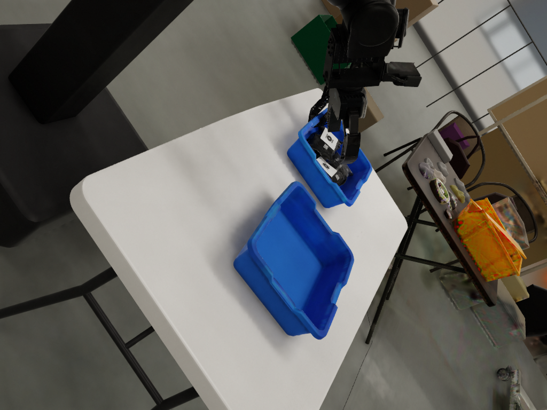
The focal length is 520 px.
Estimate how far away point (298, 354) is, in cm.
101.6
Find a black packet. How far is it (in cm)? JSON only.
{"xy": [325, 149], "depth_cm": 146.6}
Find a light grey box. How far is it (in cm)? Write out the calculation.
Location: (439, 144)
Endpoints: (430, 131), (449, 161)
Size in the image = √((449 - 430)² + (161 - 131)²) = 36 px
True size ≈ 19.6 cm
Depth = focal length × true size / size in the image = 520 × 19.6 / 36 = 283.1 cm
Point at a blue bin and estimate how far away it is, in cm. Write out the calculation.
Location: (283, 259)
Endpoints: (262, 219), (335, 311)
Size in the image = √((335 - 262)² + (311 - 219)²) = 117 px
True size ≈ 24.3 cm
Depth = focal length × true size / size in the image = 520 × 24.3 / 117 = 108.0 cm
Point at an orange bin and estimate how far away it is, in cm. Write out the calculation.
Location: (475, 217)
Endpoints: (466, 206), (510, 275)
Size in the image = √((510 - 466)² + (275 - 206)²) = 82 px
True size ≈ 35.9 cm
Depth = focal length × true size / size in the image = 520 × 35.9 / 82 = 227.7 cm
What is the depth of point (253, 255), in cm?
92.7
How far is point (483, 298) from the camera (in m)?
2.289
